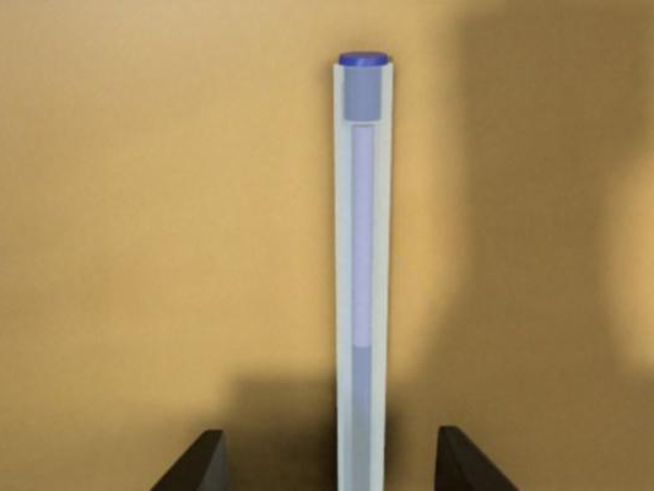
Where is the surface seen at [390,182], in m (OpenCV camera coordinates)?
(0.010, -0.010, 0.105)

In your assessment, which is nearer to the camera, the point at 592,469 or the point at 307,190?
the point at 307,190

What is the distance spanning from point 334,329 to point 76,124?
0.052 metres

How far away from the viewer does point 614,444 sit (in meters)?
0.125

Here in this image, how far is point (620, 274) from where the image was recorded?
0.365 feet

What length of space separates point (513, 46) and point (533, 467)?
0.076m

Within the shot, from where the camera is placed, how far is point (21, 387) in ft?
0.397

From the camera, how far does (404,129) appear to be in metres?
0.102

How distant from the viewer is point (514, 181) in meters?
0.105

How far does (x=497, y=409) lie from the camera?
0.400ft

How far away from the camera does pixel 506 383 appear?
0.393 feet

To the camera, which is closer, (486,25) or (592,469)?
(486,25)

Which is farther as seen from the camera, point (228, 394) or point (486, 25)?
point (228, 394)

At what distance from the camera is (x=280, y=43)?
97 mm

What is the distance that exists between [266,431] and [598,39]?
0.084 m

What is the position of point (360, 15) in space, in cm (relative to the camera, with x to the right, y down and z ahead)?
(0.5, -3.2, 9.5)

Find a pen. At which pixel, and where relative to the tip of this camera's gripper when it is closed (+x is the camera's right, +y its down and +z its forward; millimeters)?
[365, 140], offset (5, -49, -15)

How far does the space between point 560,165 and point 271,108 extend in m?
0.044
